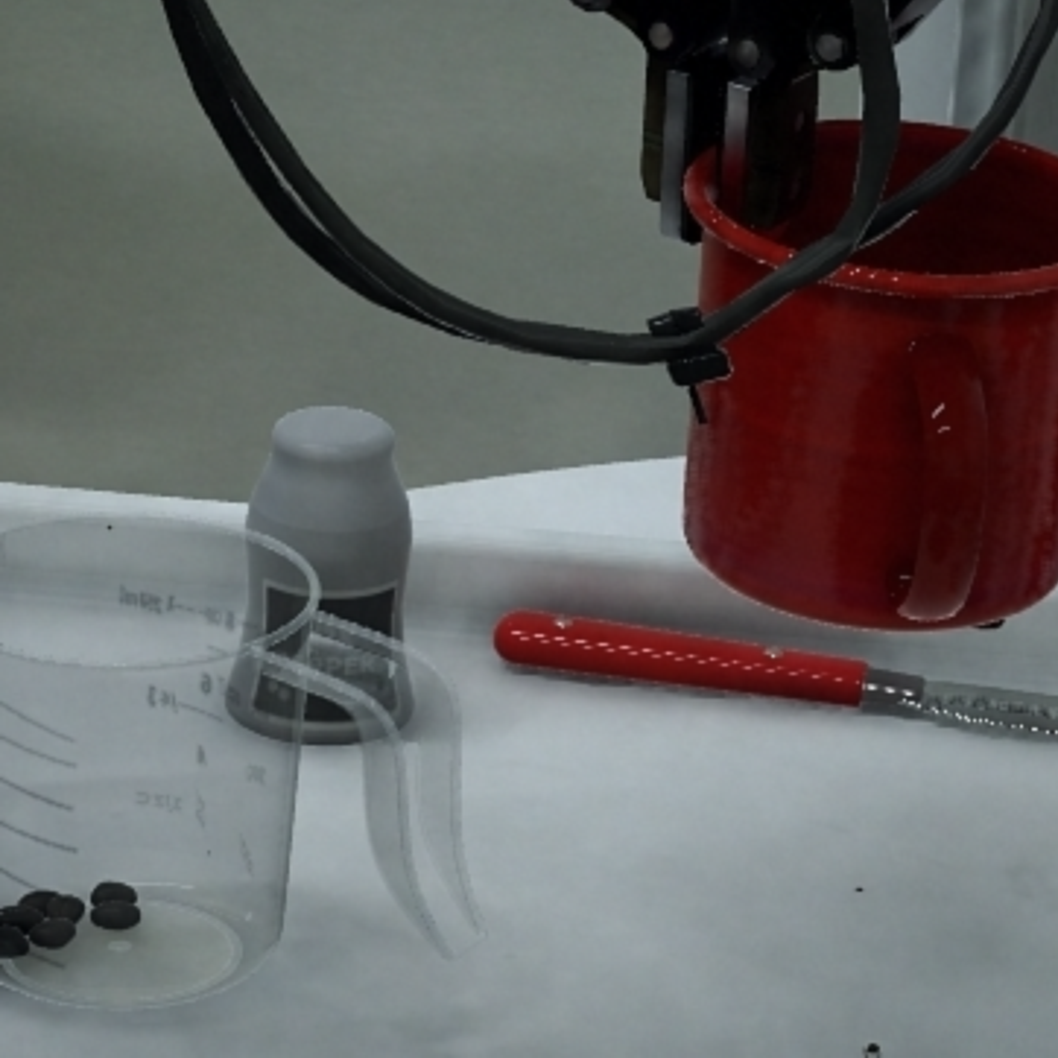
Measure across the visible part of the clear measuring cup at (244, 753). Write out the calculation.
Real size ≈ 9.6 cm
Edge pixels: (244, 529), (244, 979)
Size in pixels = 979 − 529 = 450 px
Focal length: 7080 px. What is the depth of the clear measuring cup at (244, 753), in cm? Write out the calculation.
Distance from the camera = focal length × real size / size in pixels = 7080 × 9.6 / 450 = 151.0 cm
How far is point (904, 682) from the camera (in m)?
1.65
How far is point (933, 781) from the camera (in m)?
1.61
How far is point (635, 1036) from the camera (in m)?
1.48
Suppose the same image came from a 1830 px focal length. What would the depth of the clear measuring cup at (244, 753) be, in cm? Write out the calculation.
Distance from the camera = focal length × real size / size in pixels = 1830 × 9.6 / 450 = 39.0 cm
